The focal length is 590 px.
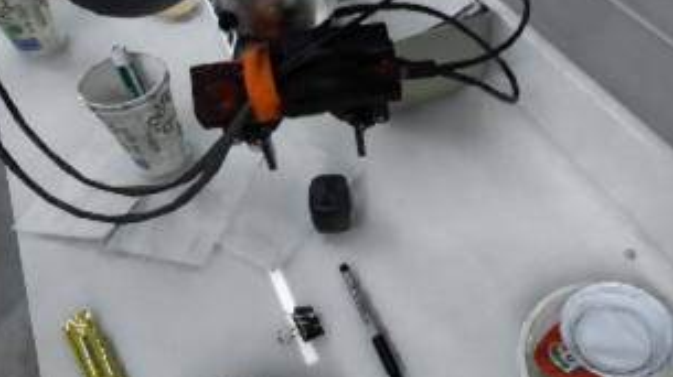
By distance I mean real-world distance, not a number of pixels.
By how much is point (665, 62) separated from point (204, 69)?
1.312 feet

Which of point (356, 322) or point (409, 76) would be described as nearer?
point (409, 76)

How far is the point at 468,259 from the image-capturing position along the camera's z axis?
605mm

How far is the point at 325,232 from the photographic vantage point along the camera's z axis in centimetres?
64.0

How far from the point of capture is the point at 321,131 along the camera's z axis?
0.752 metres

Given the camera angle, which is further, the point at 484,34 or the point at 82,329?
the point at 484,34

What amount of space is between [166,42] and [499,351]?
2.141 feet

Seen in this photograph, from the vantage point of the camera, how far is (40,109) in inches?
33.03

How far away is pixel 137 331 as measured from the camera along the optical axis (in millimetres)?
608

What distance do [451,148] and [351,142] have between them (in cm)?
12.3

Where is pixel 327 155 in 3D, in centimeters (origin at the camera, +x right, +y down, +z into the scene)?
(-0.8, -4.0, 72.2)

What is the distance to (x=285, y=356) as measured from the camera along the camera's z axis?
22.38 inches

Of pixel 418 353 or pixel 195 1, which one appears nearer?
pixel 418 353

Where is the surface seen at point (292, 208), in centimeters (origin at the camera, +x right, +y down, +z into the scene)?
(-4.7, 2.2, 67.7)

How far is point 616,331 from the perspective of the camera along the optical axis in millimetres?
480

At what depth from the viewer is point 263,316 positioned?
59.8 centimetres

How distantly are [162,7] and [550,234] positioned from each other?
17.60 inches
